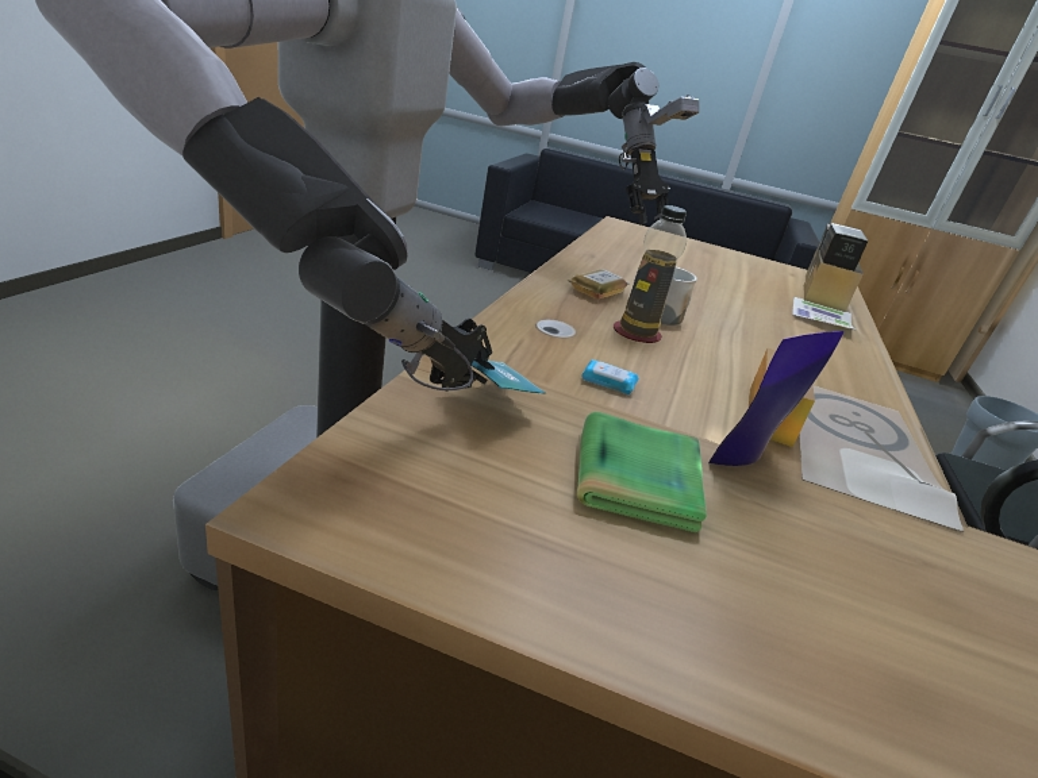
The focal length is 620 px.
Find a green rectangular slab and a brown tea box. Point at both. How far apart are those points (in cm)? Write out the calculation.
Green rectangular slab: pixel (625, 484), depth ≈ 69.0 cm
Brown tea box: pixel (835, 278), depth ≈ 149.4 cm
Gap in the image plane ≈ 74.2 cm
Depth gap = 149.4 − 69.0 = 80.4 cm
Distance = √(gap in the image plane² + depth gap²) = √(74.2² + 80.4²) = 109.4 cm
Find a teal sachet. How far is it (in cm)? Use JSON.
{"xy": [511, 377], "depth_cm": 80.8}
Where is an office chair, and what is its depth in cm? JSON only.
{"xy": [988, 501], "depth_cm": 141.4}
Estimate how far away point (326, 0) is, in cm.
80.3
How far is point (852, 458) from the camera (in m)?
0.890
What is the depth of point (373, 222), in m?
0.559
